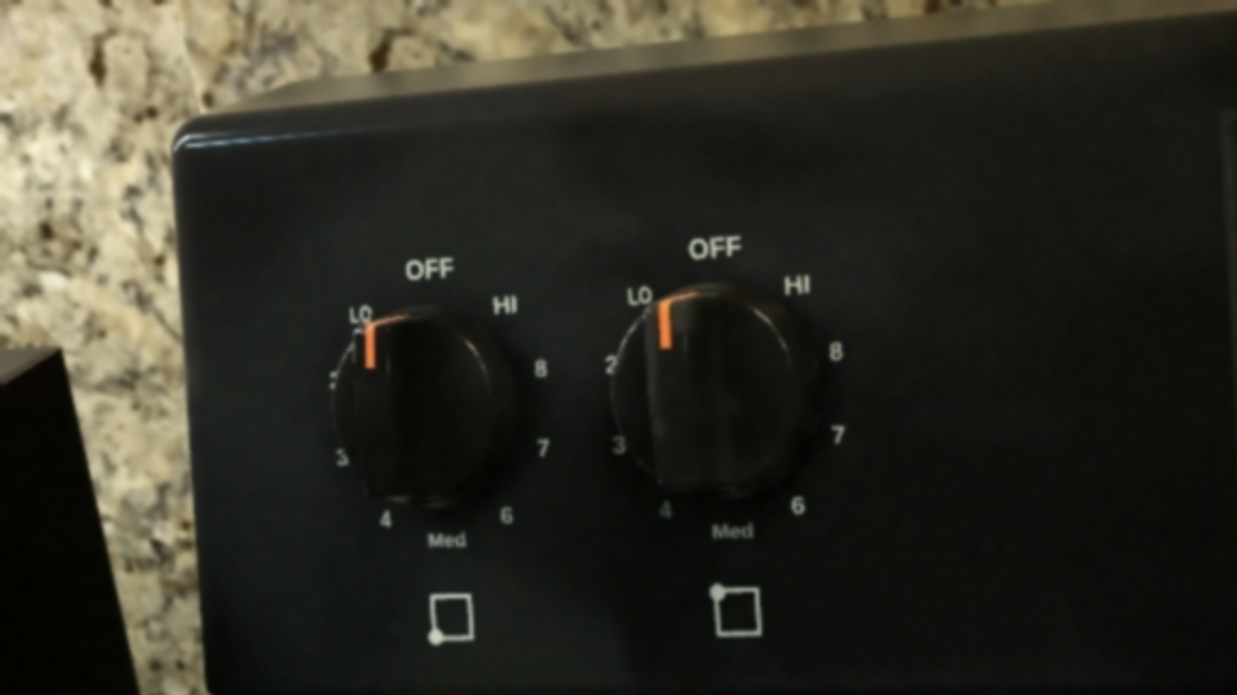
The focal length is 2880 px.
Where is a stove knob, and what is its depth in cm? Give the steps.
Pixel: (435, 414)
Edges: (424, 305), (424, 507)
Span in pixels = 507 - 305 = 202 px
True span: about 4.7 cm
Distance from the camera = focal length * true span / span in pixels = 2880 * 4.7 / 202 = 67.0 cm
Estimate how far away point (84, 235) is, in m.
0.821
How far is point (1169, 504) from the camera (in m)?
0.612
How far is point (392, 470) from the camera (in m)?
0.655
